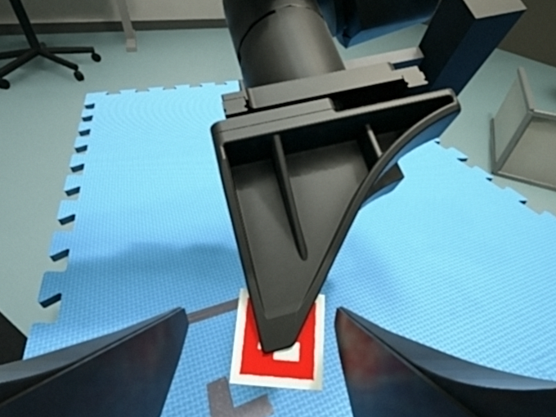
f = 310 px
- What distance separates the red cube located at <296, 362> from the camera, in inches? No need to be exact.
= 4
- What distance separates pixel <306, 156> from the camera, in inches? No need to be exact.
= 5
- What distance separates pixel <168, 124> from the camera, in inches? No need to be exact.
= 22
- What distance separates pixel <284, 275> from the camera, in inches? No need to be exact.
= 5
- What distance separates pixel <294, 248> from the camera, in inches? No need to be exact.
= 5
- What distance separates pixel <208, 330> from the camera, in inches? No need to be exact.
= 10
